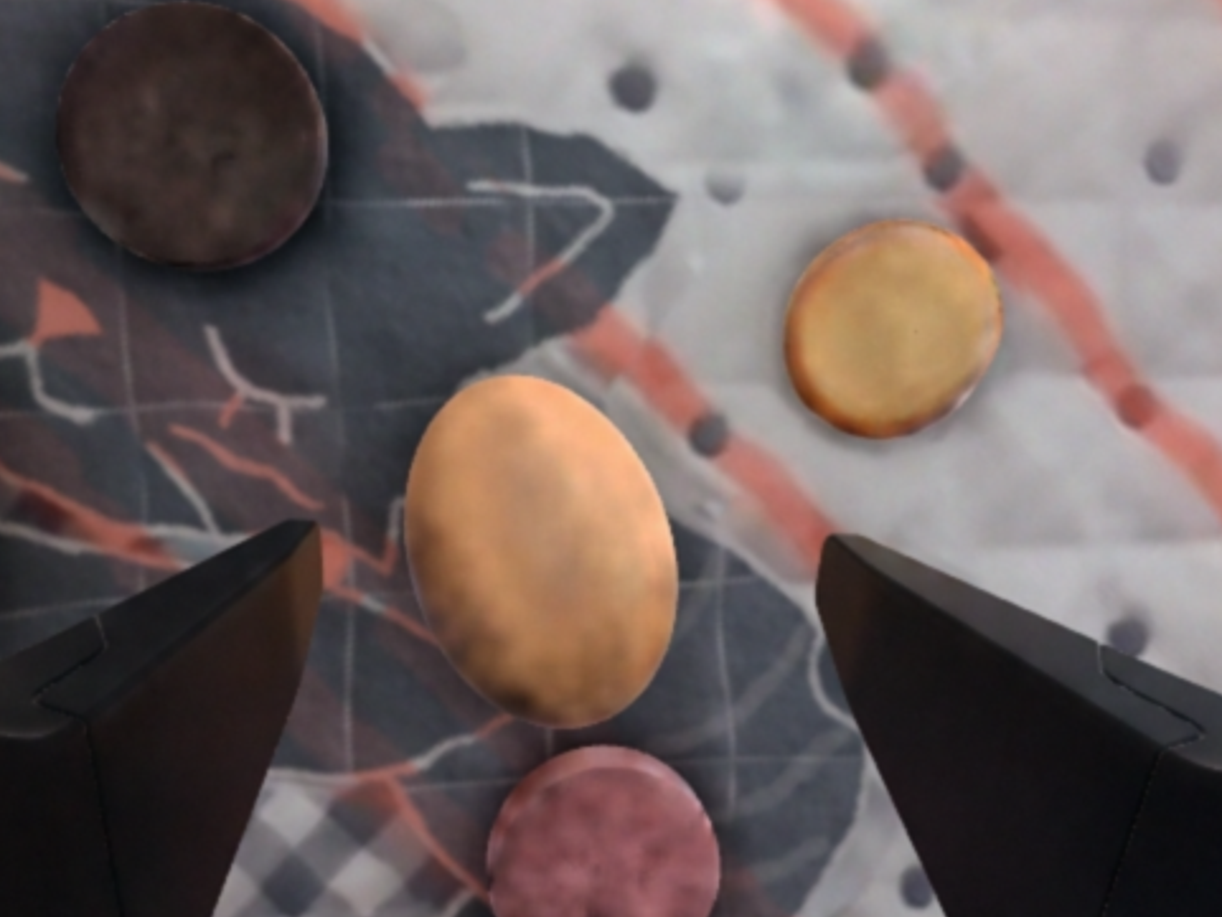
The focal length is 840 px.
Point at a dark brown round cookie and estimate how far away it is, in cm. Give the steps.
Location: (189, 135)
Endpoints: (94, 38), (292, 236)
Apparent size = sqrt((292 - 94)^2 + (236 - 38)^2) = 280 px
Actual size: about 4.6 cm
Depth = focal length * actual size / apparent size = 840 * 4.6 / 280 = 13.8 cm
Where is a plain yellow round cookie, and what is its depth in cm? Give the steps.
Location: (910, 295)
Endpoints: (827, 423), (953, 233)
Apparent size = sqrt((953 - 827)^2 + (423 - 233)^2) = 228 px
Actual size: about 4.3 cm
Depth = focal length * actual size / apparent size = 840 * 4.3 / 228 = 15.8 cm
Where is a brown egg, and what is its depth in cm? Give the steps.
Location: (572, 595)
Endpoints: (482, 381), (596, 723)
Apparent size = sqrt((596 - 482)^2 + (723 - 381)^2) = 360 px
Actual size: about 5.6 cm
Depth = focal length * actual size / apparent size = 840 * 5.6 / 360 = 13.1 cm
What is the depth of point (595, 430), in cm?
13.1
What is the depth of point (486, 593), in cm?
12.3
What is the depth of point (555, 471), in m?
0.124
